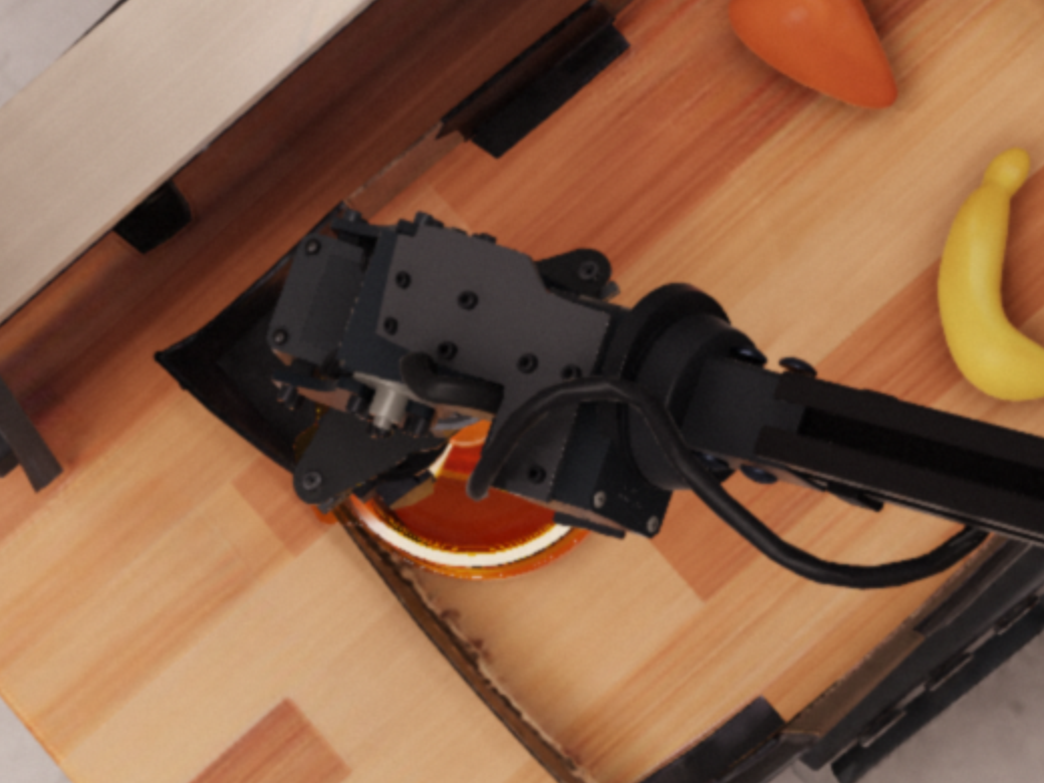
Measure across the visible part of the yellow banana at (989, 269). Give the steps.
True size ~ 6.1 cm
Edges: (977, 188), (1009, 399)
Size in pixels = sqrt((1009 - 977)**2 + (399 - 188)**2) = 213 px
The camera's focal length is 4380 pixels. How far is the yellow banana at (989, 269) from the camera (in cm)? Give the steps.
Distance from the camera = focal length * true size / size in pixels = 4380 * 6.1 / 213 = 125.4 cm
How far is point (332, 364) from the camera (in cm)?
105.7
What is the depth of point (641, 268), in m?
1.27
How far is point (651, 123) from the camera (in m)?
1.28
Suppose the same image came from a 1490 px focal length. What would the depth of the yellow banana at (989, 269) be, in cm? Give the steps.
Distance from the camera = focal length * true size / size in pixels = 1490 * 6.1 / 213 = 42.7 cm
